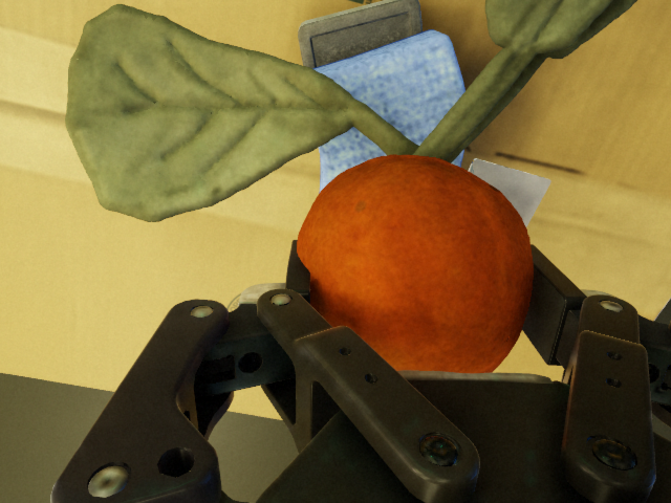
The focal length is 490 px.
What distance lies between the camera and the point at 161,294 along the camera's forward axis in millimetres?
287

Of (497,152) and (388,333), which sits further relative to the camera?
(497,152)

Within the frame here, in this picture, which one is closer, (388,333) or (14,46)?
(388,333)

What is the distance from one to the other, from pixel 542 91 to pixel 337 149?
0.372 feet

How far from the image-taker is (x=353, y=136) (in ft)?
0.655

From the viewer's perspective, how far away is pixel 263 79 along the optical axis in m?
0.160

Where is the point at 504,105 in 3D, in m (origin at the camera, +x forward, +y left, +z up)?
(0.151, -0.051, 0.044)

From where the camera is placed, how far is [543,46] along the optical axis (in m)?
0.135

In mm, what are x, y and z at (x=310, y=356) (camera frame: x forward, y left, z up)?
(96, 5, -20)

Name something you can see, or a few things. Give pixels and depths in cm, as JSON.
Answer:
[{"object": "radish plush", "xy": [453, 282], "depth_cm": 12.4}]

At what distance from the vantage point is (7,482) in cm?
73.7

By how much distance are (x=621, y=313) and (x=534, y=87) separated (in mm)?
156

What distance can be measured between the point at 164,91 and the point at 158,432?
109 millimetres

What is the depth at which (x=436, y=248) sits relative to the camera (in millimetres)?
125

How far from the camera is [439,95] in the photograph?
0.637 ft

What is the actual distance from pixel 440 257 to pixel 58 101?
21.0 cm

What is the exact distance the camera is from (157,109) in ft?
0.493

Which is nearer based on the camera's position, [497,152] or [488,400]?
[488,400]
